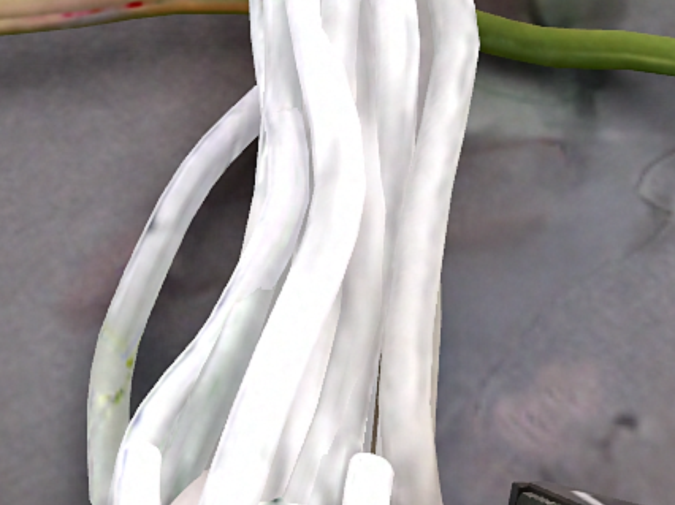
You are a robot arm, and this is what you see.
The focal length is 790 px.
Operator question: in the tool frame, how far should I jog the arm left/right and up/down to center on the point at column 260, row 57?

right by 0.6 cm, up by 5.4 cm

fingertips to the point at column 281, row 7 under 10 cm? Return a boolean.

true

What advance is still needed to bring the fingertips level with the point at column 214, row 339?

1.0 cm

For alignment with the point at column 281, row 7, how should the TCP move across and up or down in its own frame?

right by 0.9 cm, up by 6.1 cm

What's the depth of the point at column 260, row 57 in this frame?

12.8 cm

